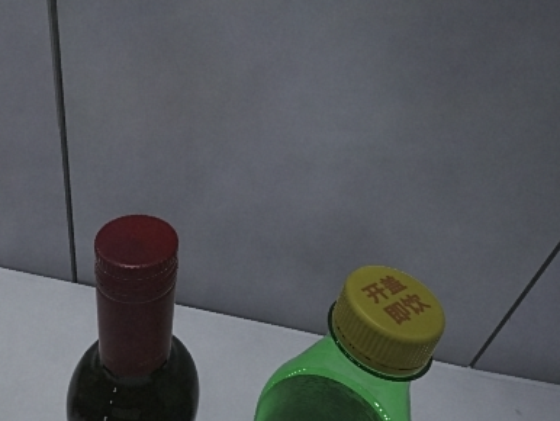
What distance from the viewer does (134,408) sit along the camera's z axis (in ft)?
0.54

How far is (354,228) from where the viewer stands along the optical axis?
350mm

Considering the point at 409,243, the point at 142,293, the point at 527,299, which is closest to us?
the point at 142,293

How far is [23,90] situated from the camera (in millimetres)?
286

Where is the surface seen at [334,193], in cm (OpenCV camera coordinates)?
(4.2, -1.4, 33.1)

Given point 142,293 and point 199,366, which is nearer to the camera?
point 142,293

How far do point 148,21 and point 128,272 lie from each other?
0.20m

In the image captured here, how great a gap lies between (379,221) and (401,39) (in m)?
0.14

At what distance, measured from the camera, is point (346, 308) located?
0.426ft

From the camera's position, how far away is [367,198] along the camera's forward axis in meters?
0.33

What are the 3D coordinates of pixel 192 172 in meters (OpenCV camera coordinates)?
(-0.074, -0.032, 0.326)

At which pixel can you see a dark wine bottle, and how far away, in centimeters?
(147, 415), 16.5 centimeters

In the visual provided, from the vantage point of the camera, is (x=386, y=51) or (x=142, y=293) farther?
(x=386, y=51)

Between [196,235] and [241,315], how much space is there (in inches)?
4.17

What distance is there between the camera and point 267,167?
32.0 centimetres

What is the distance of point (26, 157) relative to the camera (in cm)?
32.1

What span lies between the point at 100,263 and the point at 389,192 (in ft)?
0.81

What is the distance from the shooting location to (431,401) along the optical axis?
0.40 meters
